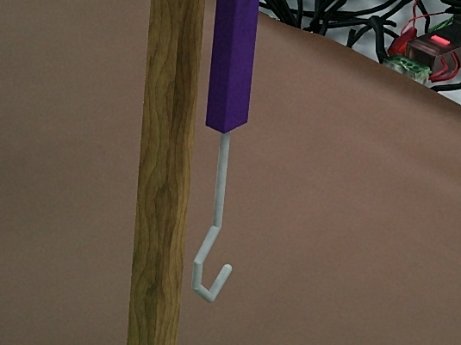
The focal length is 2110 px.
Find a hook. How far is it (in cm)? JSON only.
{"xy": [222, 113], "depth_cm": 106.7}
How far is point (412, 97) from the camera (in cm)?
160.4
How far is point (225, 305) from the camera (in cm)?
132.2
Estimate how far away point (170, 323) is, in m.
1.16
